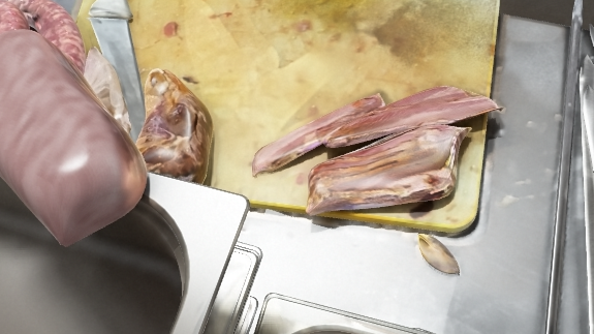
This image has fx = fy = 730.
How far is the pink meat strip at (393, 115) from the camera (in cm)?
73.0
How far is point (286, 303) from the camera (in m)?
0.623
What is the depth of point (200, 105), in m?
0.784
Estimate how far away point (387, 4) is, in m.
0.815
